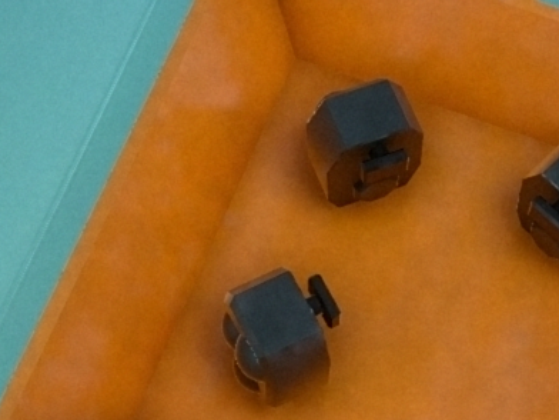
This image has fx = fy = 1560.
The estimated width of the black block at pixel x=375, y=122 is 2.5 cm.
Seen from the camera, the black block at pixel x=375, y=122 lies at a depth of 31.8 cm.
